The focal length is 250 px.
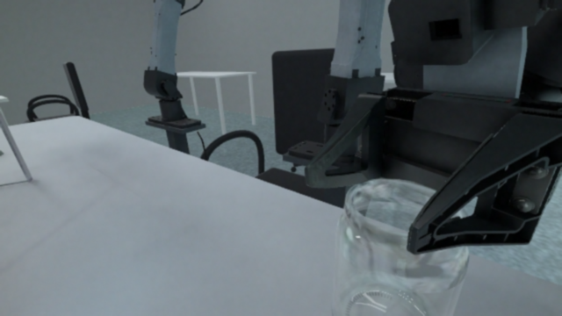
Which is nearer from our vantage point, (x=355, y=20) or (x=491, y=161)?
(x=491, y=161)

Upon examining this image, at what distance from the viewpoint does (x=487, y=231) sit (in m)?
0.117

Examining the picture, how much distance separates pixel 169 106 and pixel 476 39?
29.39 inches

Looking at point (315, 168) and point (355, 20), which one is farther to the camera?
point (355, 20)

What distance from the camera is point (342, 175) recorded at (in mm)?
166

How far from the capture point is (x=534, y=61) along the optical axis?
16.3 cm

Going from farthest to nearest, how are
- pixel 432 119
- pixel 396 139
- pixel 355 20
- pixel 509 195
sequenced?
1. pixel 355 20
2. pixel 396 139
3. pixel 432 119
4. pixel 509 195

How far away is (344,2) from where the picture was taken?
341 millimetres

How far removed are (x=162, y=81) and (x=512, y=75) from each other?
733 mm

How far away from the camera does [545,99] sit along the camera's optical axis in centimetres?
17.8

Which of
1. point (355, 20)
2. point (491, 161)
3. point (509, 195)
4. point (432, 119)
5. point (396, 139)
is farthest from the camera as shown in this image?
point (355, 20)

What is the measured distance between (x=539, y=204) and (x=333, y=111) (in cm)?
28.3

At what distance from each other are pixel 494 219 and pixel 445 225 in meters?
0.036

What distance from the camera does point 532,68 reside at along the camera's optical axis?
165mm

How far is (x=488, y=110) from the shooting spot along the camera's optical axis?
0.128 m

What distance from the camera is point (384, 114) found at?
0.178m

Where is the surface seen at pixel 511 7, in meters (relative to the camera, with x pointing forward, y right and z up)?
(0.111, 0.103, 0.067)

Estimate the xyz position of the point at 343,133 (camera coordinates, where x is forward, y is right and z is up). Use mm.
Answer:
(160, 40, 16)

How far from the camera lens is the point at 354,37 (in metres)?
0.337

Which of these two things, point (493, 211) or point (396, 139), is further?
point (396, 139)

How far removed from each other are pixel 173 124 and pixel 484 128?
0.722 metres

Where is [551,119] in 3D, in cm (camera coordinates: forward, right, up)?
(10.5, 11.5, 1.6)

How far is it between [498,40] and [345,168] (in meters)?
0.111
